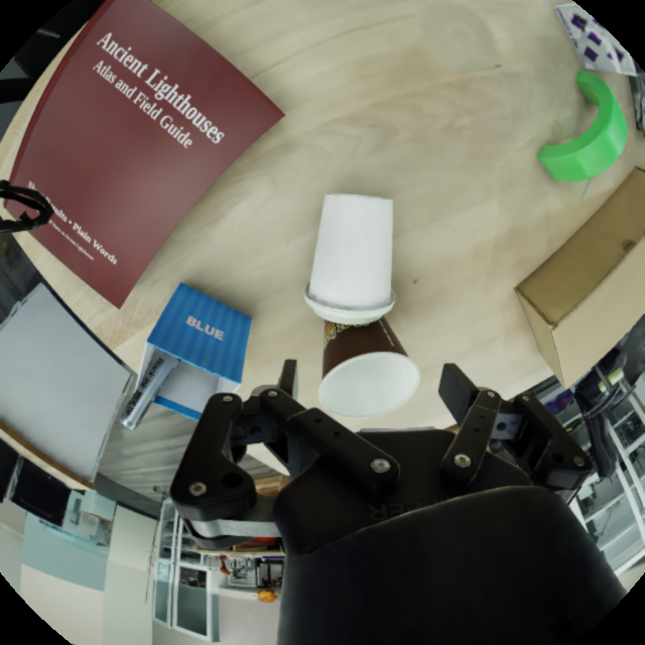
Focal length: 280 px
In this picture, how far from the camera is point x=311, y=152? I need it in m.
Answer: approximately 0.204 m
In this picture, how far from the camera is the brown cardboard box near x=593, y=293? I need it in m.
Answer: approximately 0.217 m
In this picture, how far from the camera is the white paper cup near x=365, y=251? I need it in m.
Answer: approximately 0.198 m
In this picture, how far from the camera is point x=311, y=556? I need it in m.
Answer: approximately 0.040 m
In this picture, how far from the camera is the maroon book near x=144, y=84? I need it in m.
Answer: approximately 0.119 m
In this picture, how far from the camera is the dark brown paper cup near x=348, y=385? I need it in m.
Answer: approximately 0.281 m
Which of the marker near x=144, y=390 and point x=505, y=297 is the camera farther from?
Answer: point x=505, y=297
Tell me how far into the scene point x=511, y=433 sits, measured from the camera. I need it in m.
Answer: approximately 0.107 m
